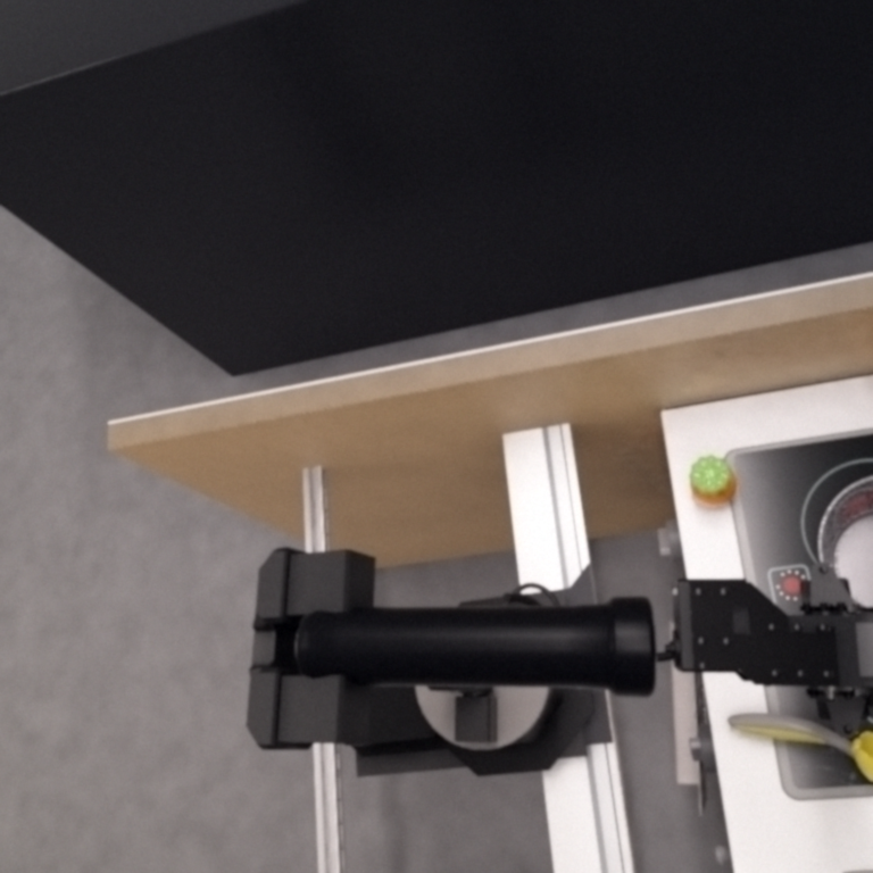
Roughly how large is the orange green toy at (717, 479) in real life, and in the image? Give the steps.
Actual size ~ 3.9 cm
Edges: (689, 485), (735, 476)
Apparent size = sqrt((735 - 689)**2 + (485 - 476)**2) = 47 px
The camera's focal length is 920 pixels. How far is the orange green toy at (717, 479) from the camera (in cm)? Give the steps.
Depth = focal length * actual size / apparent size = 920 * 3.9 / 47 = 76.3 cm
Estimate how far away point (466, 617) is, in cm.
46.9
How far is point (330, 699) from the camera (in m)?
0.47
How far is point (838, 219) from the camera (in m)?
1.31
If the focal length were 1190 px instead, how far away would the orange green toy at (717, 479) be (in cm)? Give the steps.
Depth = focal length * actual size / apparent size = 1190 * 3.9 / 47 = 98.7 cm
